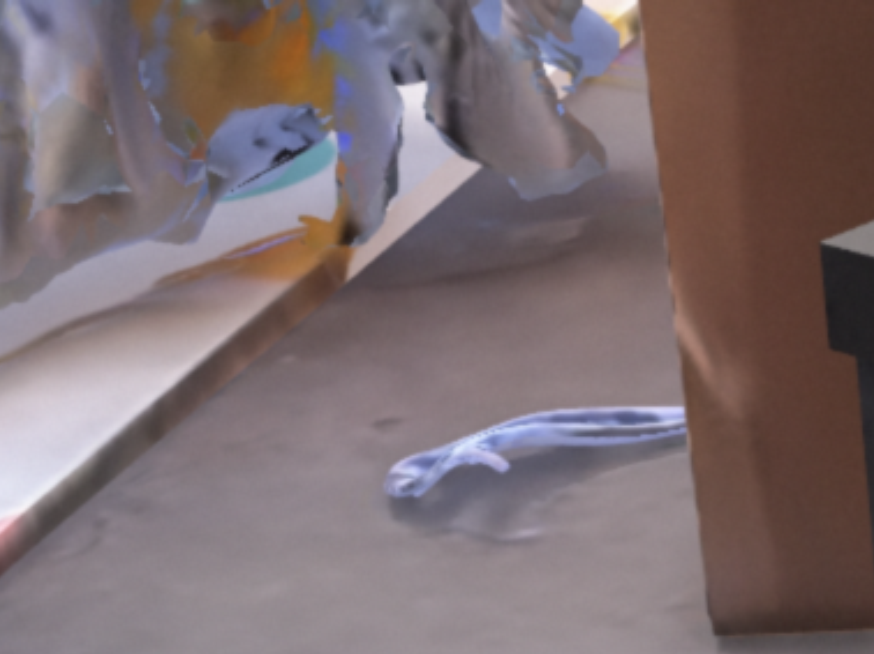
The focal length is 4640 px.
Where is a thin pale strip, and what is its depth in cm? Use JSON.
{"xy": [479, 444], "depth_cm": 131.3}
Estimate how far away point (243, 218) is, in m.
1.555
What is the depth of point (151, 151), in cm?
144.3
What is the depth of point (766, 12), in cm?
114.2
